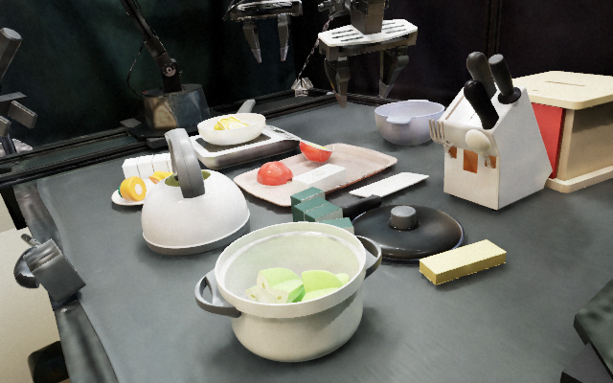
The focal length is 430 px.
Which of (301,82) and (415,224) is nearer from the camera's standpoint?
(415,224)

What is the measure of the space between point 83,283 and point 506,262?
39.9 centimetres

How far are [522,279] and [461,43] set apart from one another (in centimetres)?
58.5

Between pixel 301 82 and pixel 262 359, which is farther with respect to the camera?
pixel 301 82

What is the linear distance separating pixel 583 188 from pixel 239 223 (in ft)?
1.385

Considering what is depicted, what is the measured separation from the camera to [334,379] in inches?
11.56

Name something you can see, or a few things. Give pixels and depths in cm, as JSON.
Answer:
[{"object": "toy kettle", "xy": [192, 212], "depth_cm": 45.1}, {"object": "white pot", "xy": [229, 281], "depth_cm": 34.6}, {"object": "red tomato", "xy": [272, 168], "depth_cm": 62.3}, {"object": "yellow block", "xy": [449, 260], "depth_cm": 38.7}, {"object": "white pan", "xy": [232, 138], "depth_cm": 69.8}]

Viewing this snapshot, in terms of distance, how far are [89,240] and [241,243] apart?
26.2 cm

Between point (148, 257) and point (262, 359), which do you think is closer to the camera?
point (262, 359)

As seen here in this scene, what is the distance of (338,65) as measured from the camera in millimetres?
623

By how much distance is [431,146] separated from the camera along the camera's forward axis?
72.5 centimetres

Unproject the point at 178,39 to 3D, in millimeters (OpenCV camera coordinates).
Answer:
(-317, -376, 1054)

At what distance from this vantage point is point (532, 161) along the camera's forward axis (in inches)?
19.37

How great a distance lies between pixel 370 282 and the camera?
15.37 inches

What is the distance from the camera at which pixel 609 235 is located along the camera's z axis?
1.394 feet

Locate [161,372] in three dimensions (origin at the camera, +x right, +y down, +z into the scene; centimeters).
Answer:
(-10.7, 13.4, 31.4)

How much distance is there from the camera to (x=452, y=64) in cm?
85.0

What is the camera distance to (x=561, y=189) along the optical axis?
20.39 inches
